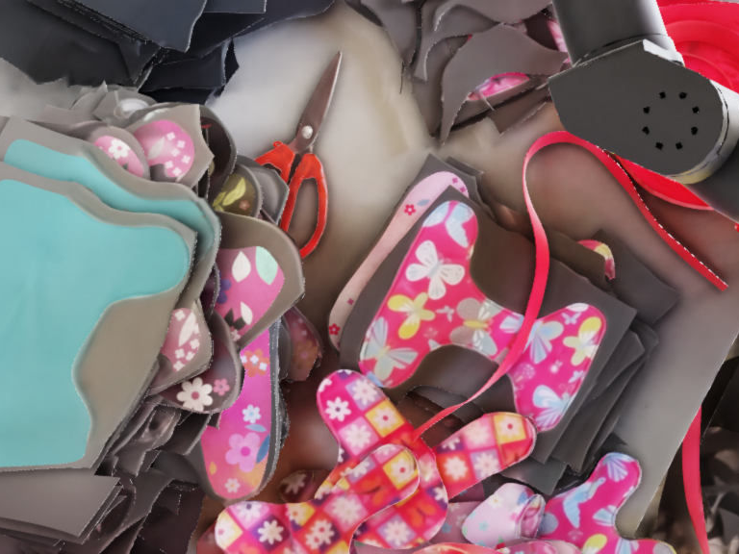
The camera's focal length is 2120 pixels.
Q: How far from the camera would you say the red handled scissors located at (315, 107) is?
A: ~1.95 m
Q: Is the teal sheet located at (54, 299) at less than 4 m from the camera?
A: Yep
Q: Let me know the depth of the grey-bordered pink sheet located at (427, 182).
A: ~1.91 m
